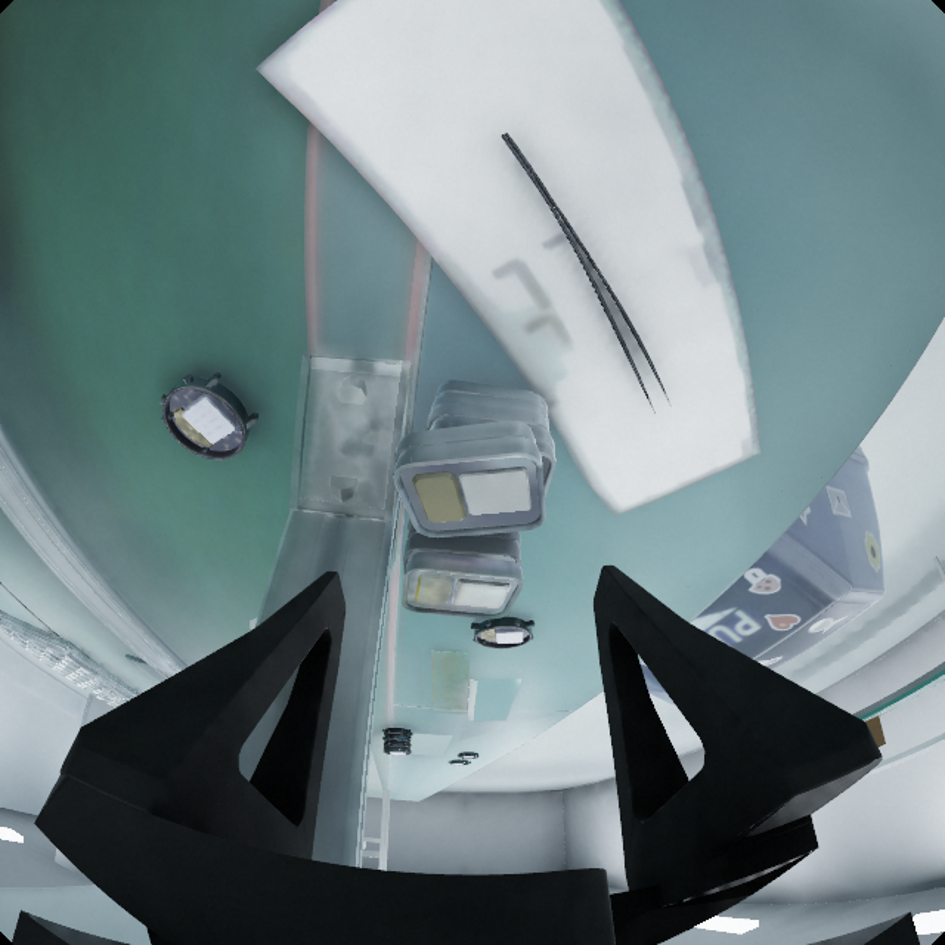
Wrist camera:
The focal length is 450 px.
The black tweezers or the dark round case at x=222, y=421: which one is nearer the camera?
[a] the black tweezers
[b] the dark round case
[a]
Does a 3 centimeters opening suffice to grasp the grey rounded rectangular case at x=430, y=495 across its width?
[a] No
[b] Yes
[a]
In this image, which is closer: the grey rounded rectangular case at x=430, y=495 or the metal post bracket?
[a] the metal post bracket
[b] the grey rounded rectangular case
[b]
